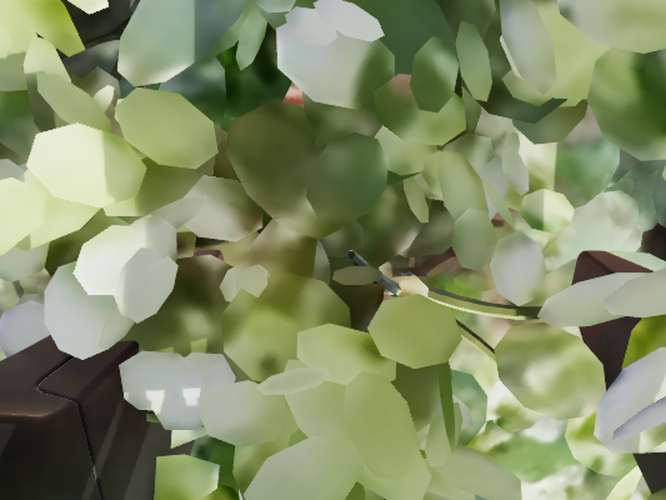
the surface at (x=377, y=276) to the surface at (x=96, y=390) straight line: 3.1 centimetres
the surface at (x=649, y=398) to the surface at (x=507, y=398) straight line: 8.1 centimetres
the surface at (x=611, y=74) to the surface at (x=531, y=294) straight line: 3.8 centimetres
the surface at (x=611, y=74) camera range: 6.7 centimetres
